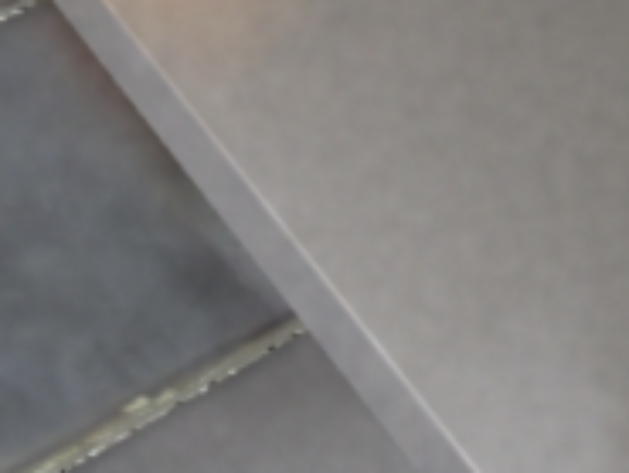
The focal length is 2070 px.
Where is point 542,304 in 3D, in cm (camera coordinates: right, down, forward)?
(9.1, 2.7, 82.5)

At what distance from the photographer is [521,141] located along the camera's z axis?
0.872 metres

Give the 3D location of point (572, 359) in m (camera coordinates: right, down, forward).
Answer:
(0.101, 0.048, 0.814)

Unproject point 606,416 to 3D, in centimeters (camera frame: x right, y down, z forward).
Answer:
(11.3, 7.0, 80.1)

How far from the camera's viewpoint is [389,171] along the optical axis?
2.778 ft

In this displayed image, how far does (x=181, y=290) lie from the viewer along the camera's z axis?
1.320 m

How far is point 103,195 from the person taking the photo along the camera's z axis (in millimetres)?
1349

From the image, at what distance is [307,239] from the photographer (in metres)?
0.818

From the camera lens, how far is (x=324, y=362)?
4.317 ft

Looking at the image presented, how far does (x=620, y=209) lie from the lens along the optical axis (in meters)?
0.863

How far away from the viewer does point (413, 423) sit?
0.796 metres

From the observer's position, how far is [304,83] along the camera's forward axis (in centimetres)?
86.4
